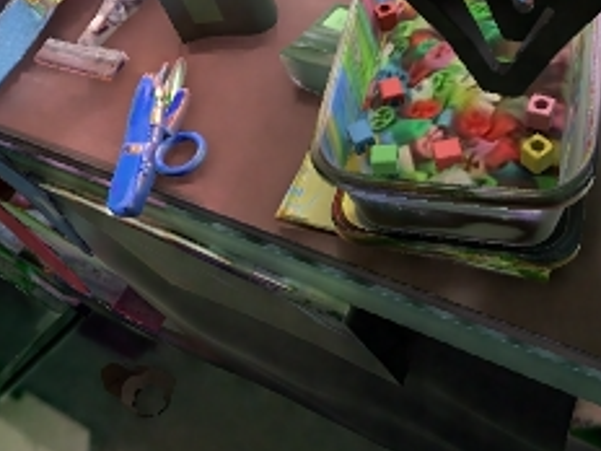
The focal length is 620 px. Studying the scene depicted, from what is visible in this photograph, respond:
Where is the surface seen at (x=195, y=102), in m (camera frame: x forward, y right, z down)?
(0.418, -0.070, -0.085)

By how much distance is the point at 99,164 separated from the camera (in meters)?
0.411

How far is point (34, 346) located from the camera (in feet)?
5.326

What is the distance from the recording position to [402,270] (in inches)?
12.48

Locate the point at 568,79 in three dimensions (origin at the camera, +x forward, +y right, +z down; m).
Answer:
(0.291, 0.134, -0.073)

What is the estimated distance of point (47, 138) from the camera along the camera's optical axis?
17.19 inches

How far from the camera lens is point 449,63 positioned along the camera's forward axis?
0.298 metres

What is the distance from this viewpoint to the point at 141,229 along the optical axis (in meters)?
0.435

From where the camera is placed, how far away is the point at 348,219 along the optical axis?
31.6 centimetres

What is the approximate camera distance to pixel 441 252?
299 millimetres

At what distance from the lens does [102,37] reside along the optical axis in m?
0.474

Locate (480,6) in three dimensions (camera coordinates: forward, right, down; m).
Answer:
(0.314, 0.097, -0.118)

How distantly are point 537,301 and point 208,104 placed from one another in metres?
0.244

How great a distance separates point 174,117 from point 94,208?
0.102m
